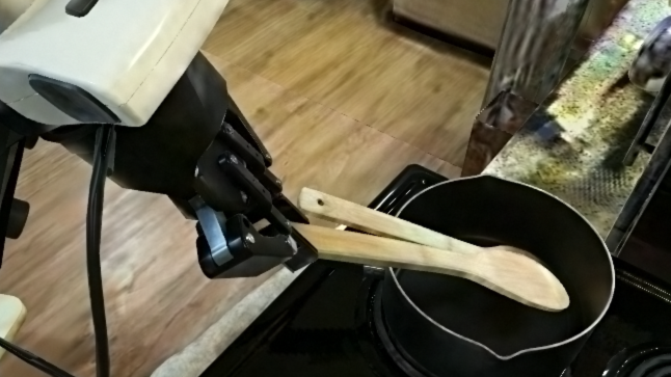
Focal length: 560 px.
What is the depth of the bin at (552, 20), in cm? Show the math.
Physical span: about 22.3 cm
Opposite edges: (503, 20), (574, 38)
Span in pixels = sqrt((574 - 503)^2 + (38 - 20)^2) = 73 px
Depth = focal length * physical span / span in pixels = 560 * 22.3 / 73 = 171.1 cm
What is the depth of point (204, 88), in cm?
24.9
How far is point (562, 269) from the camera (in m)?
0.597
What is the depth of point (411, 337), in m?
0.514
